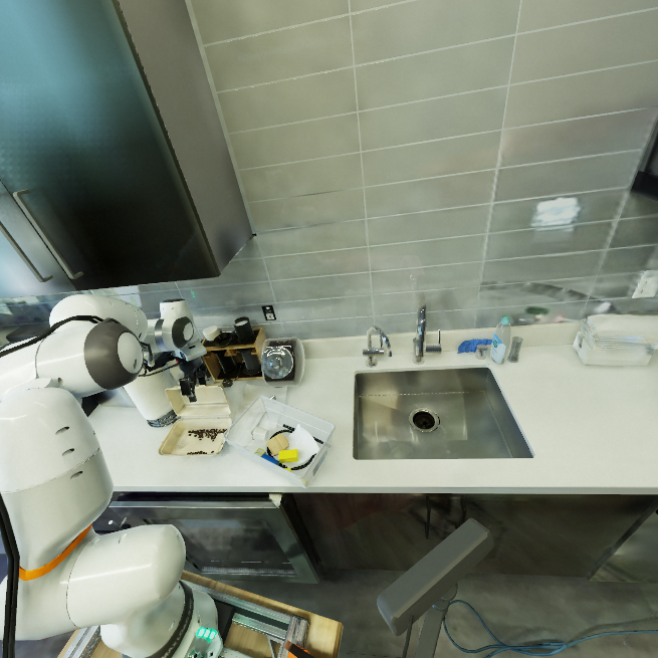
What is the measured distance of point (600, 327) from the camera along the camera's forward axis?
3.548 feet

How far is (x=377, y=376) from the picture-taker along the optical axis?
1.340 metres

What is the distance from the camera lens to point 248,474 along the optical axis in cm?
101.7

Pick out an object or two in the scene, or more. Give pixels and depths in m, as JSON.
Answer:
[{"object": "dish soap bottle", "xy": [499, 336], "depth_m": 1.170}, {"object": "beige container", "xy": [204, 419], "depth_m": 1.188}, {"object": "paper towels", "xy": [640, 343], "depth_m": 1.056}, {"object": "clear plastic bin", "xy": [253, 417], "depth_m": 1.119}, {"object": "large faucet spout", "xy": [422, 325], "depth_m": 0.979}]

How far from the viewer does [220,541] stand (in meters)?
1.199

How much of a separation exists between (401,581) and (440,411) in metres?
0.982

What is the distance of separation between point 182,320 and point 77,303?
0.354m

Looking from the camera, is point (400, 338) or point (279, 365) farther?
point (400, 338)

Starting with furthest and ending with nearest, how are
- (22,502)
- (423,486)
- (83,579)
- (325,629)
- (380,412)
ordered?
(380,412) → (423,486) → (325,629) → (83,579) → (22,502)

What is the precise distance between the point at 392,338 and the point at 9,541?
117.1 centimetres

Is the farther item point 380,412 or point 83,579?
point 380,412

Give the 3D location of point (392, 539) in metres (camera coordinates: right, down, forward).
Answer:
(0.242, 0.803, 1.185)

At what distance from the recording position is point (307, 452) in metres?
1.034

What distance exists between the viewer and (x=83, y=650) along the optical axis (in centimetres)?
69.0

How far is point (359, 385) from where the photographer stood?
138.4 centimetres

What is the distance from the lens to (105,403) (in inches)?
53.72

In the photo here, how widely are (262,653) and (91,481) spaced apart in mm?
562

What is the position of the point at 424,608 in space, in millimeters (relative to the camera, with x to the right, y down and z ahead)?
(115, 335, 375)
